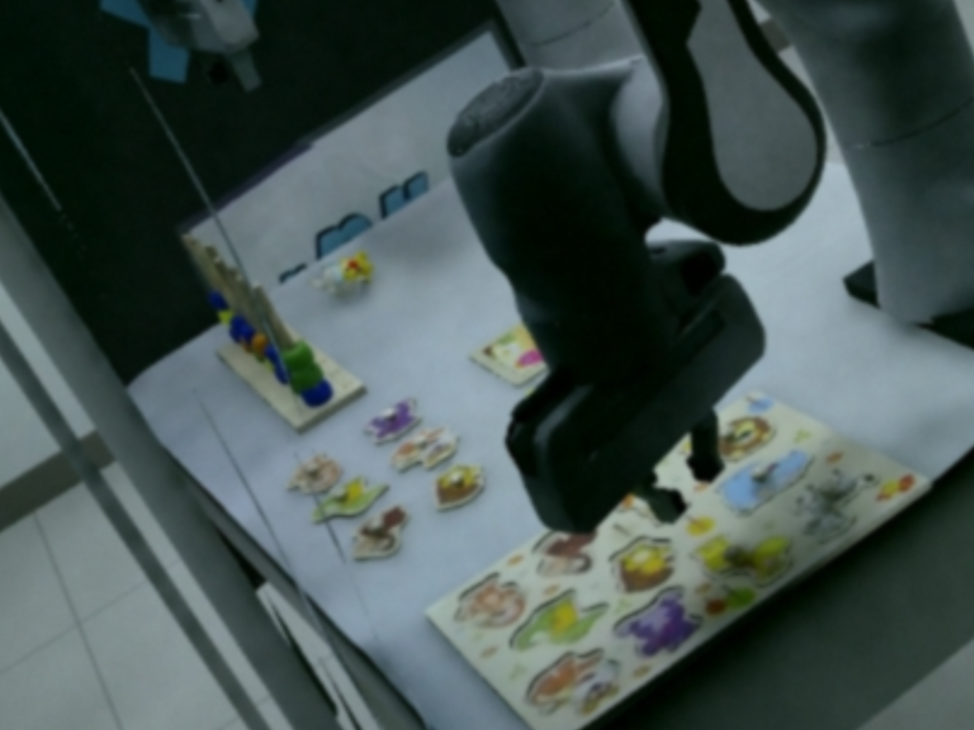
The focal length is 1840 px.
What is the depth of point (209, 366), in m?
1.899
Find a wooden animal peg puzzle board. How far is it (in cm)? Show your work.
Pixel: (576, 636)
Edges: (488, 683), (841, 435)
Apparent size = √((841 − 488)² + (683 − 435)²) = 431 px
Actual size ≈ 29.3 cm
Distance from the camera = focal length × actual size / apparent size = 1840 × 29.3 / 431 = 125.1 cm
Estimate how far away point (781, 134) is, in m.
1.010
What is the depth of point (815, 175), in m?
1.029
